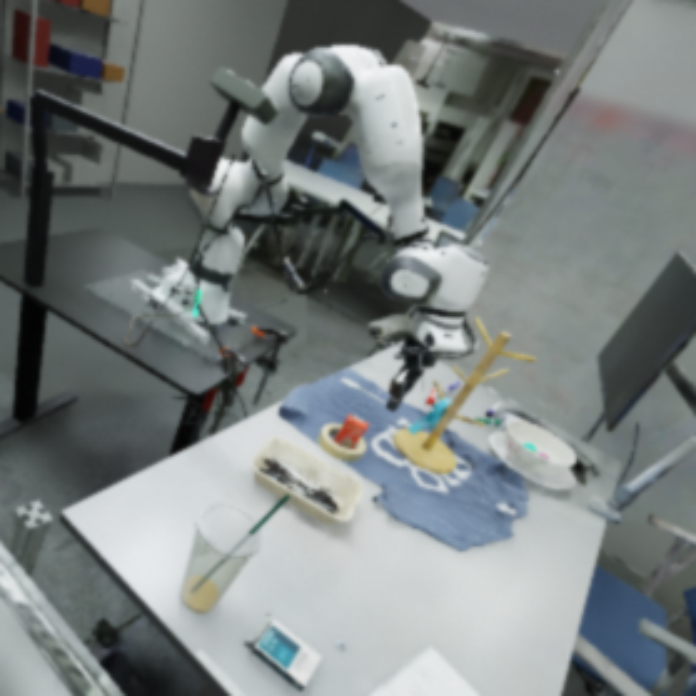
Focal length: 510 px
how much behind the wooden mug tree at (425, 452) is the white bowl at (552, 445) -> 25 centimeters
Is the small box at (288, 667) or the blue shirt at (442, 502) the nearer one? -> the small box
Hey, which is nearer the camera, the surface at (672, 674) or the surface at (687, 298)? -> the surface at (672, 674)
Can you tell me which is farther away, the surface at (604, 365) or the surface at (530, 275)? -> the surface at (530, 275)
How much distance separates the camera from the surface at (240, 208)? -> 124 centimeters
How far is the surface at (400, 143) from where the picture was taken? -> 105 centimeters
How far is the surface at (400, 116) from where the picture was taken? -> 104 centimeters
Now find how far the white bowl at (552, 445) is from the small box at (288, 667). -> 115 centimeters
